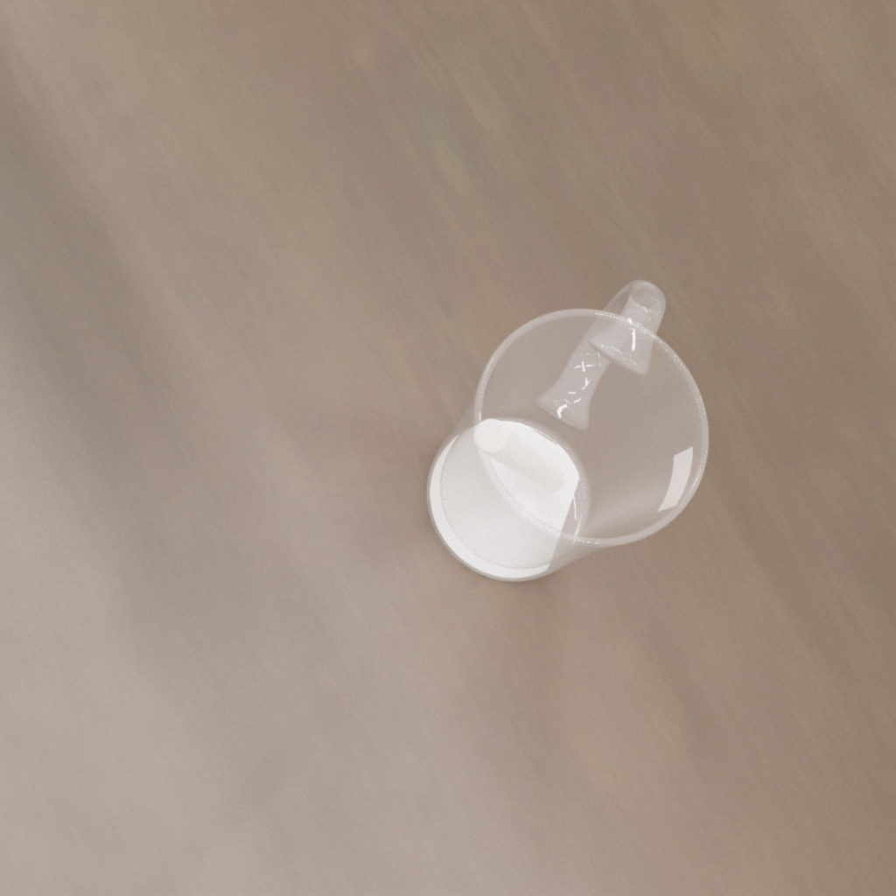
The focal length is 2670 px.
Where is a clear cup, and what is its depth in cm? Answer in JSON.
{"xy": [618, 416], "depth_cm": 96.3}
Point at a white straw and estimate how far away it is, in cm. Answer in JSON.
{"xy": [511, 451], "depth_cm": 87.6}
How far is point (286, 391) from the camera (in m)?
0.988
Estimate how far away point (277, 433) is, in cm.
98.3
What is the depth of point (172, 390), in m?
0.977
